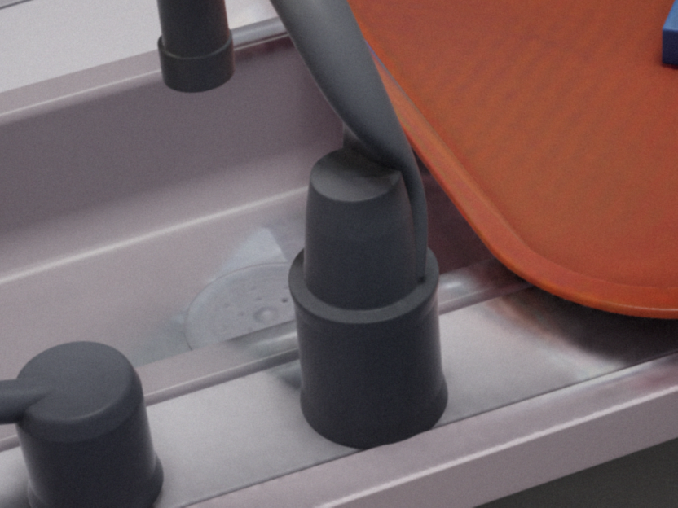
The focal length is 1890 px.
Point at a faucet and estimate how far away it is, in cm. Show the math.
Pixel: (375, 394)
Opposite edges: (305, 219), (426, 208)
Apparent span = √((426 - 305)² + (219 - 208)²) = 121 px
True span ≈ 3.3 cm
Distance from the camera = focal length × true span / apparent span = 1890 × 3.3 / 121 = 51.5 cm
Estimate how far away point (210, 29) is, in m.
0.57
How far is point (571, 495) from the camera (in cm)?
58.3
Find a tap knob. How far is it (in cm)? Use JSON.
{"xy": [115, 461], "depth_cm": 50.9}
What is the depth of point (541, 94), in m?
0.65
